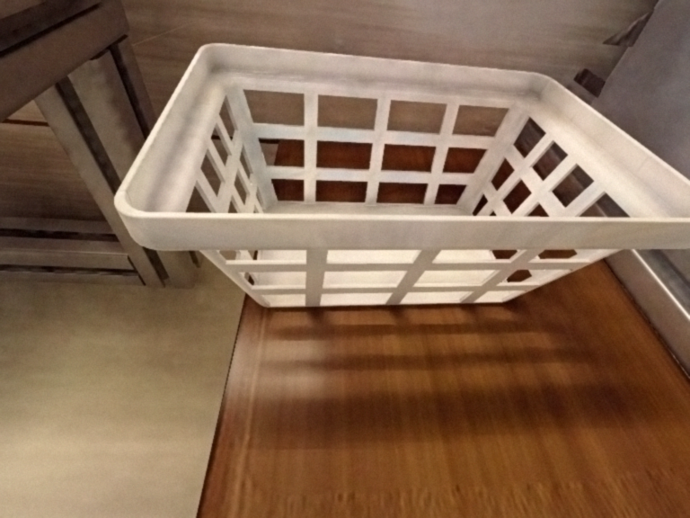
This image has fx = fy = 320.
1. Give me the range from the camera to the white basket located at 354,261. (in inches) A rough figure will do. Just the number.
4
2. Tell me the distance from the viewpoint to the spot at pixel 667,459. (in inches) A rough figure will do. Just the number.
4
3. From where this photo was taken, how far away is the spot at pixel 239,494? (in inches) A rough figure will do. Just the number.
3
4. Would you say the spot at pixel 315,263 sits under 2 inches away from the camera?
no
